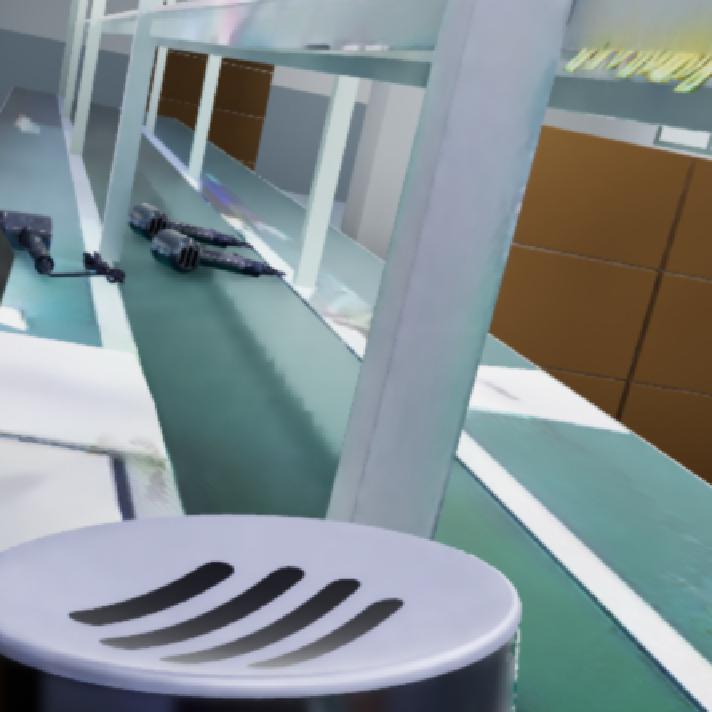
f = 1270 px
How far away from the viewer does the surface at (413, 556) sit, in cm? 17.7 cm
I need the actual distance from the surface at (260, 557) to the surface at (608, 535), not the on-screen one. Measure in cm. 121.7 cm
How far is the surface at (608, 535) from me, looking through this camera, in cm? 135.5 cm
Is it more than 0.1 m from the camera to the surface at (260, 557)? yep
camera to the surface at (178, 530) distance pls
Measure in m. 0.185 m
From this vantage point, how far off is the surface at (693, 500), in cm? 158.0 cm
